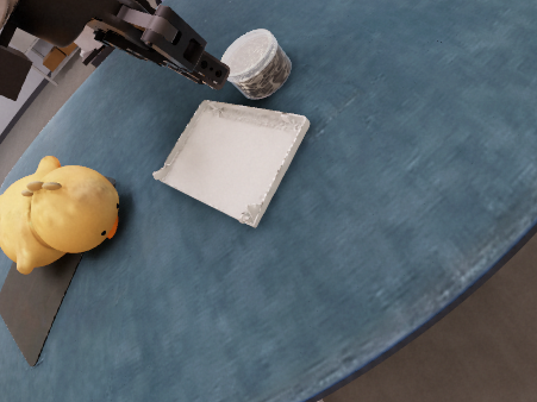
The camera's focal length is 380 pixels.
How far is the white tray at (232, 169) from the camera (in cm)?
34.5
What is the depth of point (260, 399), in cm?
20.7
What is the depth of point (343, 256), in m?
0.228
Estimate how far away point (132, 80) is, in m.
0.572
